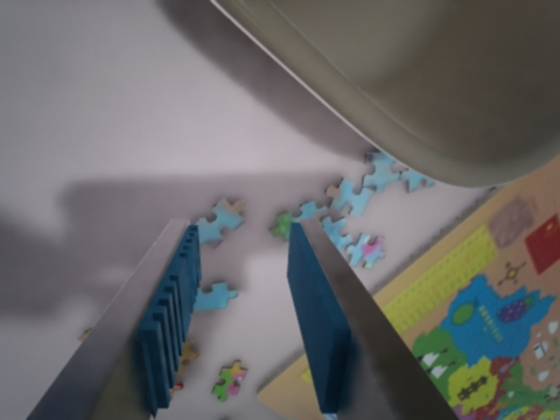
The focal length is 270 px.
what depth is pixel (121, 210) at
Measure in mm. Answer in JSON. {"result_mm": 141}
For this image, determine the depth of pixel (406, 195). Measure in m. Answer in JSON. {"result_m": 0.204}
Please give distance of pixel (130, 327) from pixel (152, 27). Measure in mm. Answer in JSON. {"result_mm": 137}
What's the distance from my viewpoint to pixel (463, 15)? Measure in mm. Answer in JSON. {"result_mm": 151}
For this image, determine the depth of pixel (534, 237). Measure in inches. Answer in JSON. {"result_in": 10.0}
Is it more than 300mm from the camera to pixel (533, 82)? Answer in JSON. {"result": false}
